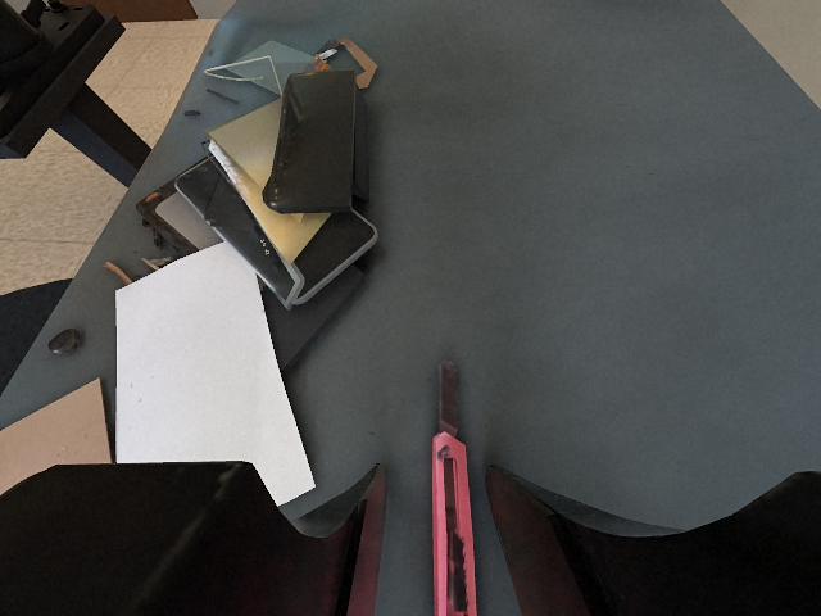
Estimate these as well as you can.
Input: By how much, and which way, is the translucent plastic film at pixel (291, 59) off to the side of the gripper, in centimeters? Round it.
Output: Left by 13 centimeters.
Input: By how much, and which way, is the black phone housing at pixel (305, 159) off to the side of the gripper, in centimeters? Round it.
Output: Left by 8 centimeters.
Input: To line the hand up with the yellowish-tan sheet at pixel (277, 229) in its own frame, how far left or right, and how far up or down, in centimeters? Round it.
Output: Left by 9 centimeters, up by 10 centimeters.
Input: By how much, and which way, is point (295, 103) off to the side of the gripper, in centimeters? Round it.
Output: Left by 10 centimeters.
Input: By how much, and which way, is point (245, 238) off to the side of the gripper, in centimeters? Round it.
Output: Left by 11 centimeters.
